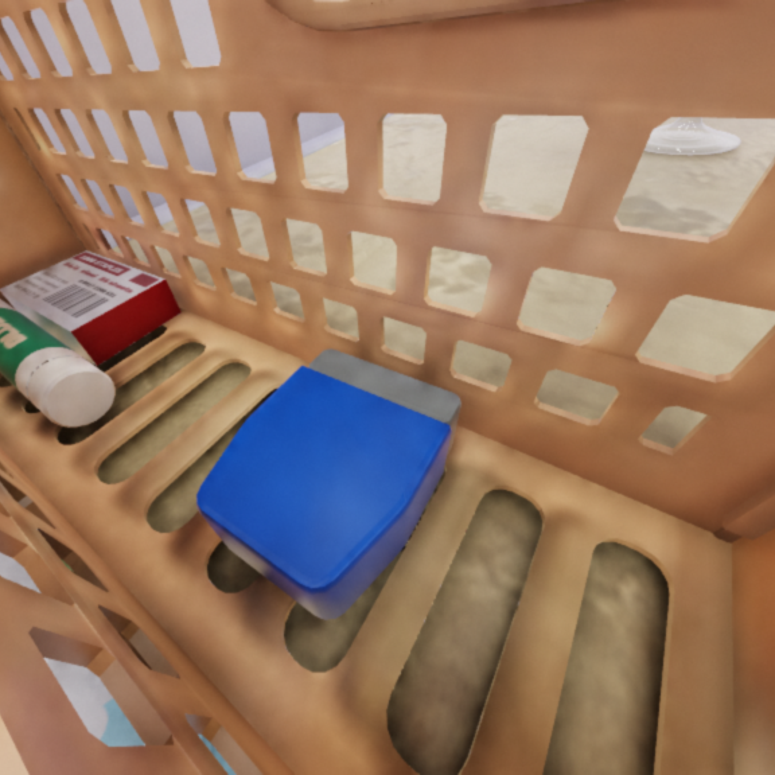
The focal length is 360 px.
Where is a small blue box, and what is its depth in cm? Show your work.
Pixel: (331, 454)
Edge pixels: (257, 570), (407, 376)
Apparent size = sqrt((407 - 257)^2 + (570 - 376)^2) = 245 px
Physical size: about 5.3 cm
Distance from the camera = focal length * physical size / apparent size = 360 * 5.3 / 245 = 7.8 cm
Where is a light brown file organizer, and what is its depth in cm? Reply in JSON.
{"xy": [768, 666], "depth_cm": 5.6}
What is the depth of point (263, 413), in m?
0.084
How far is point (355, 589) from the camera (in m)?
0.068
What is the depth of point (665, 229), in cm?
18.2
